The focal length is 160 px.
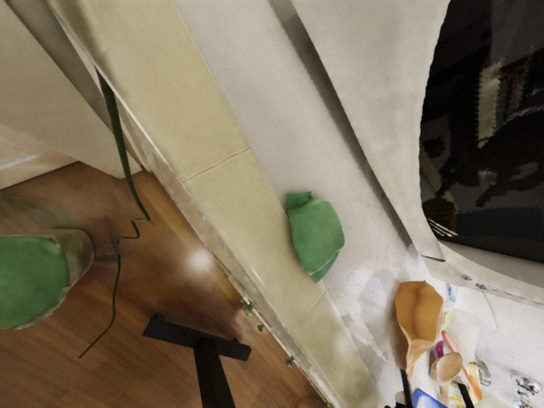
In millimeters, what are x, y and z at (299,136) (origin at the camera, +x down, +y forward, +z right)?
(-65, 155, 27)

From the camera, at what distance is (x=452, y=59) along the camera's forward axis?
0.320 feet

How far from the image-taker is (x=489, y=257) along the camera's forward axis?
189mm

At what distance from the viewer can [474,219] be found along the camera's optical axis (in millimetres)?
171

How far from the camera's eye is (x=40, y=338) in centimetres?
63.7

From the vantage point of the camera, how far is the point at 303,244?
0.134 metres

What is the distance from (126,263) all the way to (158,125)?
981mm

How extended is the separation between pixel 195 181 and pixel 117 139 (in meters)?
0.149

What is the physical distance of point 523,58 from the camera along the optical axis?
3.34 inches

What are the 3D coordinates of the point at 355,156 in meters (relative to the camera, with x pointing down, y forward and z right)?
(-0.060, 0.205, 0.105)

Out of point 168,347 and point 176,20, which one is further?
point 168,347

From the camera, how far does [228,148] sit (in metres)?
0.113

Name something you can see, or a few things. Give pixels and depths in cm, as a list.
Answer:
- orange sachet (413,312): 25.5 cm
- white sheet (466,322): 42.6 cm
- wooden spoon (447,363): 36.9 cm

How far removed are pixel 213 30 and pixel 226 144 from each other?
0.079 meters

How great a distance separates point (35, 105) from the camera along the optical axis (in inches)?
8.58

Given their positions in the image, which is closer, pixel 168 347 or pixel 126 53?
pixel 126 53

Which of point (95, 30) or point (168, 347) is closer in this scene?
point (95, 30)

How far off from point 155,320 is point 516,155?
3.640 feet
